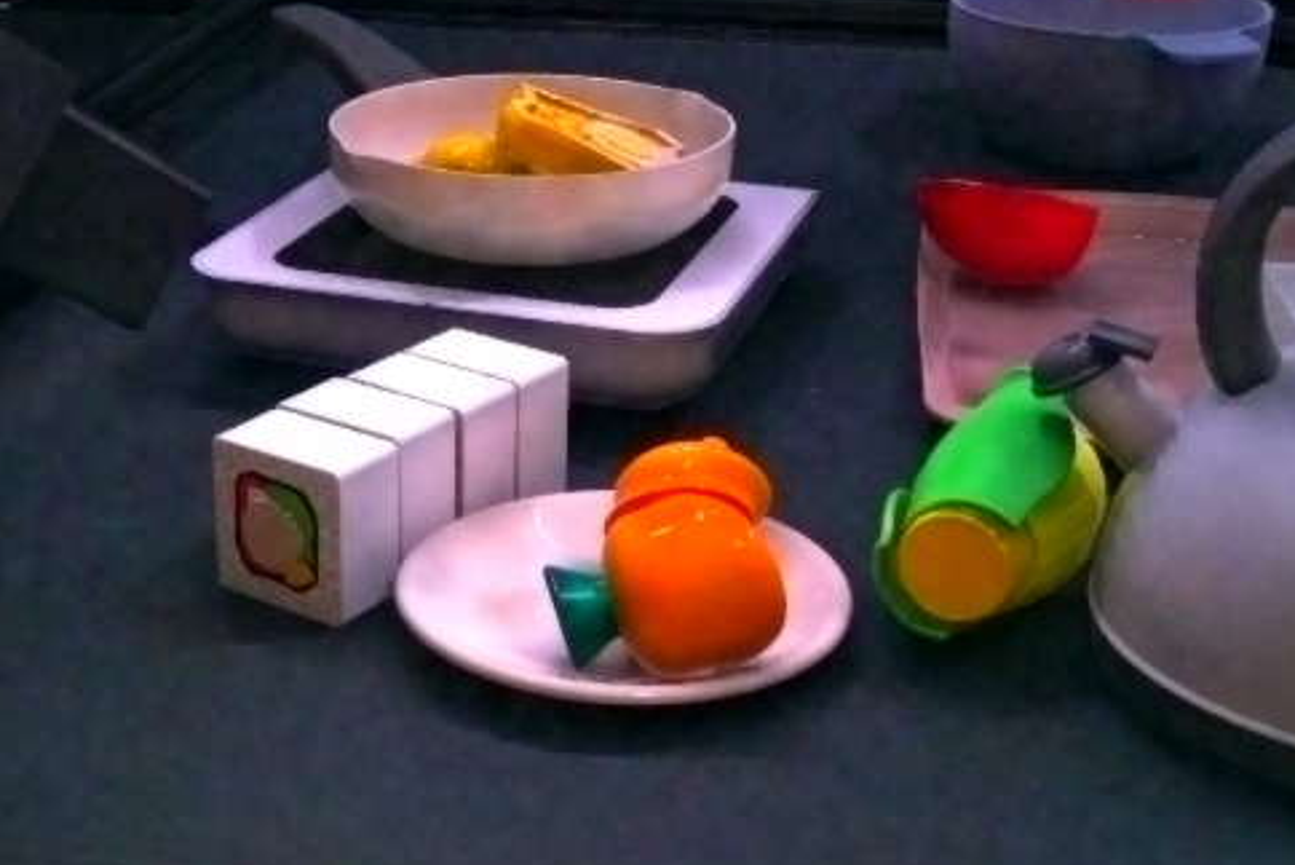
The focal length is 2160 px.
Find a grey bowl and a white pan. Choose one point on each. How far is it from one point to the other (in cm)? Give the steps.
Grey bowl: at (1183, 87), depth ≈ 78.0 cm
White pan: at (608, 210), depth ≈ 57.8 cm
Offset across the image ≈ 23.2 cm
Depth offset = 78.0 - 57.8 = 20.2 cm
Distance = √(offset across the image² + depth offset²) = √(23.2² + 20.2²) = 30.8 cm
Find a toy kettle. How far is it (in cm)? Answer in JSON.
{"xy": [1245, 577], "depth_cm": 41.4}
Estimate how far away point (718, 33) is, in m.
1.011
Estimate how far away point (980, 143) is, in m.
0.852
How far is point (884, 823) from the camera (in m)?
0.411
